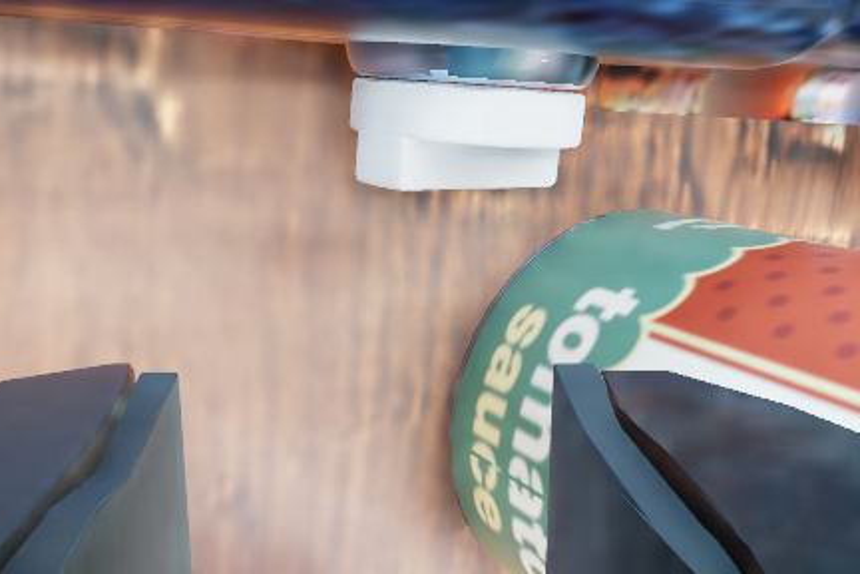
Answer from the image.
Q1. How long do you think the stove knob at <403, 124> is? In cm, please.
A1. 2.4 centimetres

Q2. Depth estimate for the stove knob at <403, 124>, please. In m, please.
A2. 0.112 metres

